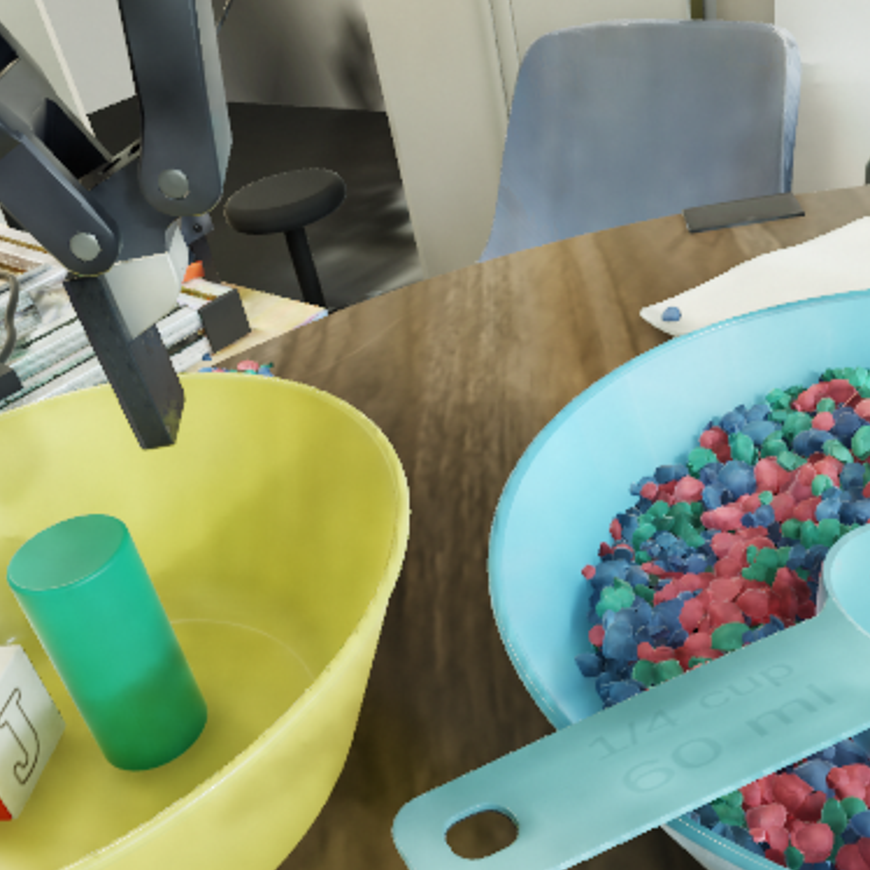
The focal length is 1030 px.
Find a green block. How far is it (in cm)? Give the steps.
Position in the image: (108, 650)
Endpoints: (53, 526), (170, 760)
Size in pixels = √((170 - 53)² + (760 - 526)²) = 262 px
Real size ≈ 6.4 cm
Distance = focal length × real size / size in pixels = 1030 × 6.4 / 262 = 25.2 cm
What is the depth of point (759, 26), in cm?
169.0
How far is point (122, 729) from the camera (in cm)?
24.8
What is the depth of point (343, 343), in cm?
44.5
